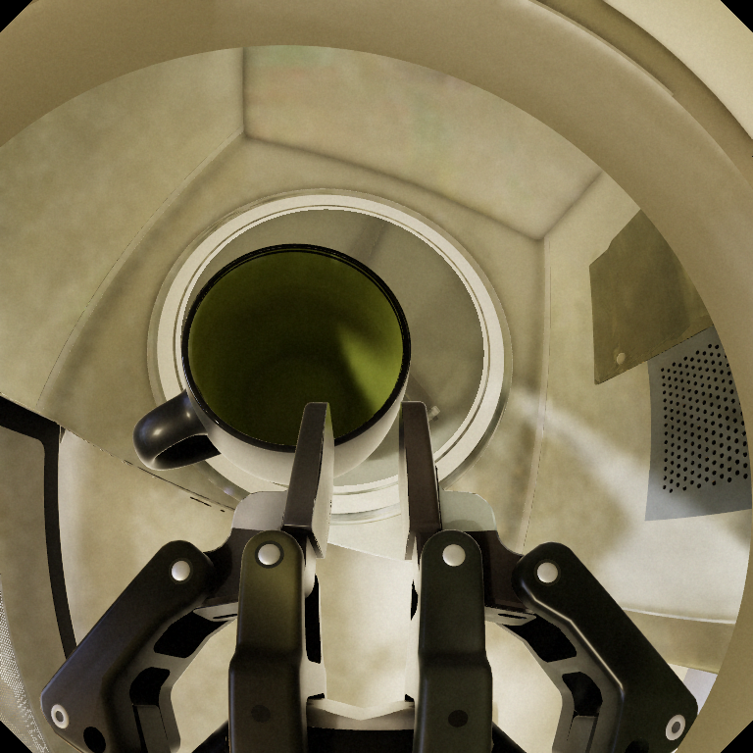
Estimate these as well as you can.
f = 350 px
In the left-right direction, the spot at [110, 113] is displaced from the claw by 6 inches to the left.
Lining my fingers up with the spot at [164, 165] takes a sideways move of 7 inches to the left.
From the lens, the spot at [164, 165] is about 8 inches away.
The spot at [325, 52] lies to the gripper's left.
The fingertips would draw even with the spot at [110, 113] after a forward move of 6 inches.
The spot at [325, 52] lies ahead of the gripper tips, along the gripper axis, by 11 inches.
